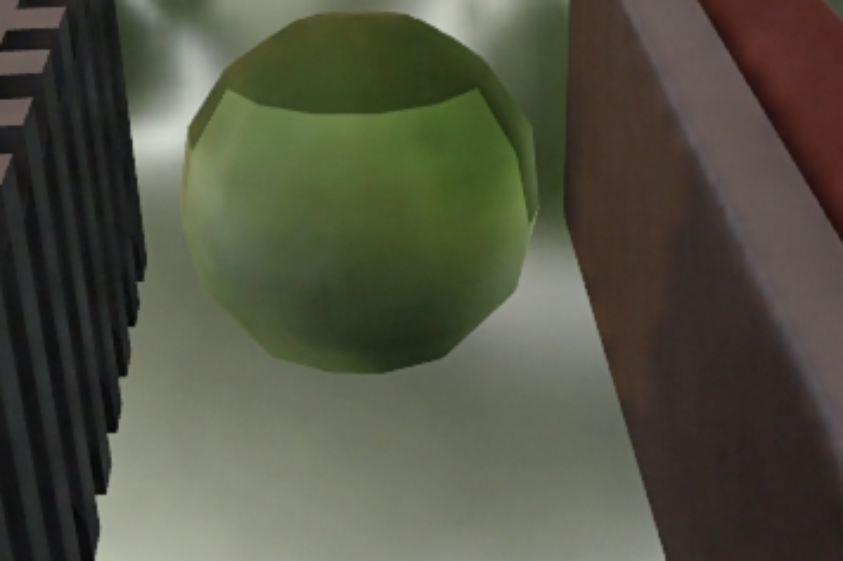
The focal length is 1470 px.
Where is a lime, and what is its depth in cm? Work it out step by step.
Position in the image: (337, 190)
Edges: (359, 12), (359, 373)
Size in the image = 373 − 12 = 361 px
Real size ≈ 2.0 cm
Distance from the camera = focal length × real size / size in the image = 1470 × 2.0 / 361 = 8.1 cm
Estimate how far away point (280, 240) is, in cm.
7.7
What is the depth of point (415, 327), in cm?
7.9
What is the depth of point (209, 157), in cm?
8.1
